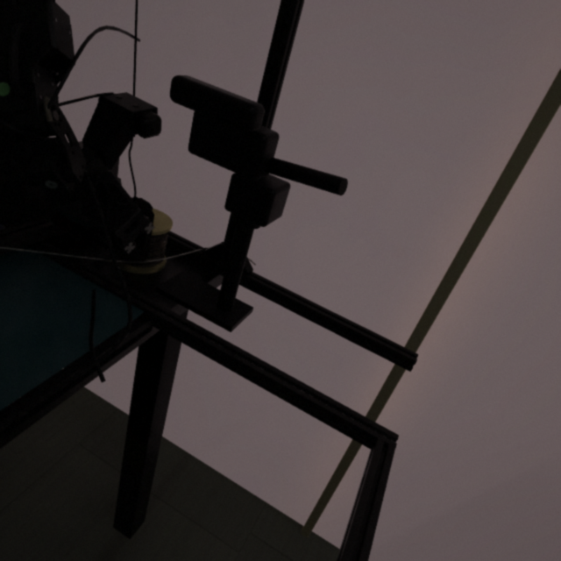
Input: What's the distance to the spot at pixel (140, 279) from the camera position? Tell me briefly.
Output: The depth of the spot at pixel (140, 279) is 59.5 centimeters.
Input: Tell me the distance from the camera to the spot at pixel (117, 410). Use a full sentence.
Output: The picture puts the spot at pixel (117, 410) at a depth of 125.6 centimeters.
Input: Looking at this photo, what's the depth of the spot at pixel (56, 443)? Use a full sentence.
Output: The distance from the camera to the spot at pixel (56, 443) is 112.2 centimeters.
Input: From this vantage point, how far off is the spot at pixel (273, 553)? Use a full sentence.
Output: The camera sees the spot at pixel (273, 553) at a depth of 104.3 centimeters.
